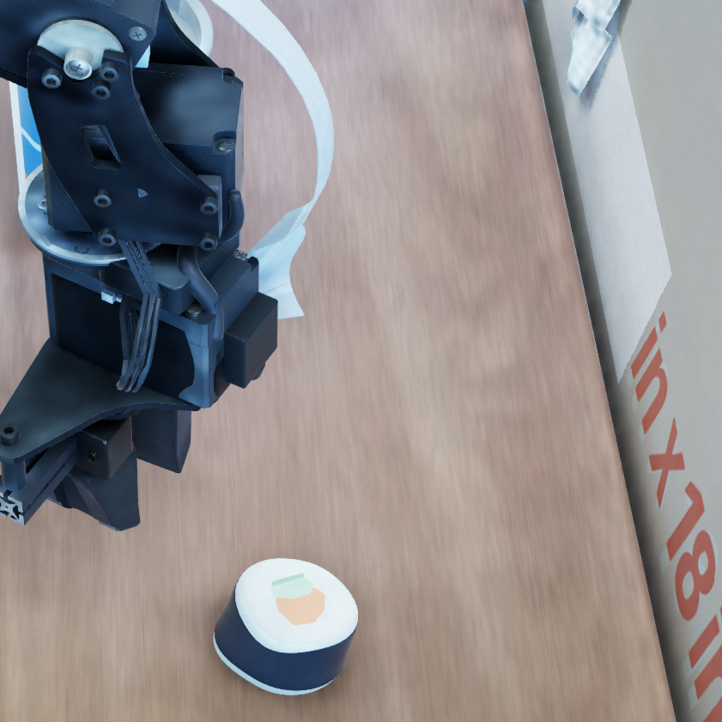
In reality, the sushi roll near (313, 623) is 38 millimeters wide.
